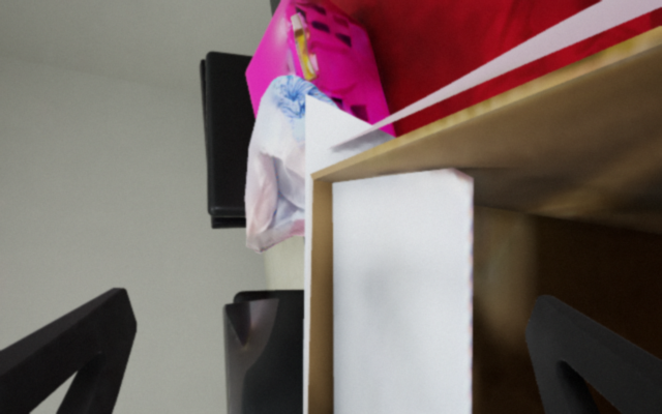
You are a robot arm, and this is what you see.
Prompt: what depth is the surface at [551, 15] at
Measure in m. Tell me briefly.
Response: 0.345 m, roughly.

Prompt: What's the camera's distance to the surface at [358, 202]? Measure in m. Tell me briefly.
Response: Roughly 0.143 m from the viewpoint.

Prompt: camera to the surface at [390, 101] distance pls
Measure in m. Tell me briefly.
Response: Looks like 0.538 m.

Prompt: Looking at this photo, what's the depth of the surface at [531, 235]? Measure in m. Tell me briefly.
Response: Around 0.198 m.

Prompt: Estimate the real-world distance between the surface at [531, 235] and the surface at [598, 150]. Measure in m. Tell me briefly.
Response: 0.103 m or so.

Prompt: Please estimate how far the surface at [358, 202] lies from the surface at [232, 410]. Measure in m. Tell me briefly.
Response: approx 0.605 m

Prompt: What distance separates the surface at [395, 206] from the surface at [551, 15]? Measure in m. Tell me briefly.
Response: roughly 0.304 m

